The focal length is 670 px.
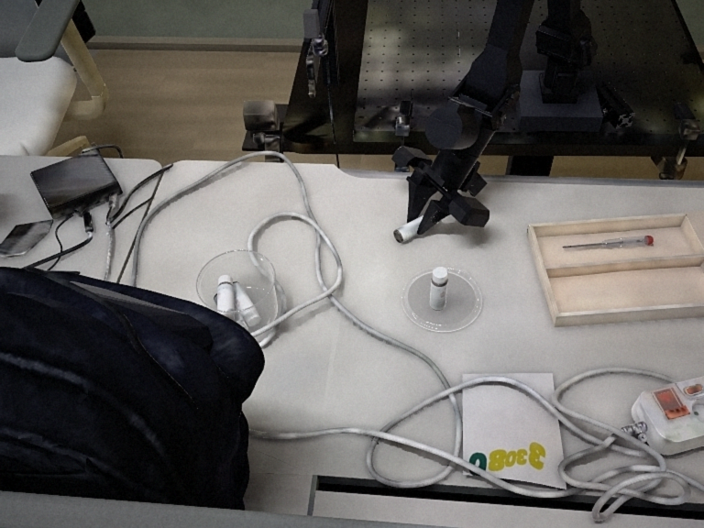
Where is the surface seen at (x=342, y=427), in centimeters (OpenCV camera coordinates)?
(-1.3, 21.5, 87.9)

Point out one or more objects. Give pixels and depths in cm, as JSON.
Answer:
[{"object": "clear plastic lid", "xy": [416, 309], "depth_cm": 99.4}, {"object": "small bottle", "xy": [406, 232], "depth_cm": 107.3}, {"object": "light grey cable", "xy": [663, 474], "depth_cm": 73.3}]

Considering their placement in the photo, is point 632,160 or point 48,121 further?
point 632,160

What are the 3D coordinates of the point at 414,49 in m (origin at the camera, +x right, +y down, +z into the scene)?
(0.130, -0.442, 1.381)

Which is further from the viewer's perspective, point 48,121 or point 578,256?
point 48,121

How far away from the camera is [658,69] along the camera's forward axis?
130.0 centimetres

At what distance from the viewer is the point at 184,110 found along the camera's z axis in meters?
2.537

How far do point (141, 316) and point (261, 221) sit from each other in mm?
593

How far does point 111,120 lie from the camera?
2.519m

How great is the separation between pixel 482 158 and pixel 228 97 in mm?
1006

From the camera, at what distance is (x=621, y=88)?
1.266 m

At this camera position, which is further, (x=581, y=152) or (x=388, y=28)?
(x=388, y=28)

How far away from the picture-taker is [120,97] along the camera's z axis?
261.0 centimetres

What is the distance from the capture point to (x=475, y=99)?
989mm

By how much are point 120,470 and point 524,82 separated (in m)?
1.032

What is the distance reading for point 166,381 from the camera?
0.501 meters

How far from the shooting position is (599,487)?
0.802 m

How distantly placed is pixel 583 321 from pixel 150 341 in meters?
0.660
